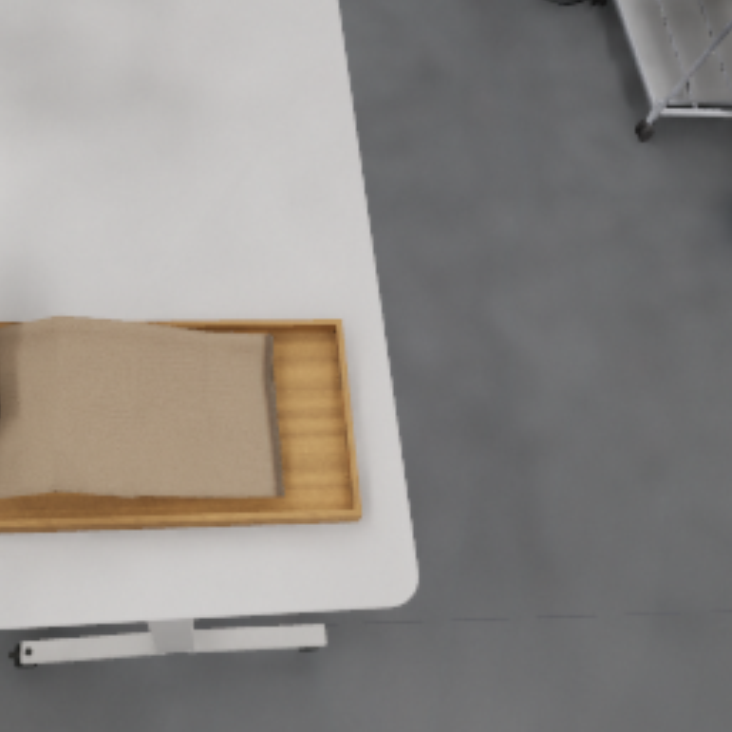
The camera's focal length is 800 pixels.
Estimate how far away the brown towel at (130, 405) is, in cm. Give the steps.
Real size ≈ 20.6 cm
Edges: (130, 322), (132, 498)
Apparent size = √((132 - 130)² + (498 - 322)²) = 176 px
Depth = focal length · real size / apparent size = 800 · 20.6 / 176 = 93.6 cm
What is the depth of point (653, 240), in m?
2.16
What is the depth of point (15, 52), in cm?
115.7
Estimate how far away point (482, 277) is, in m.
2.06
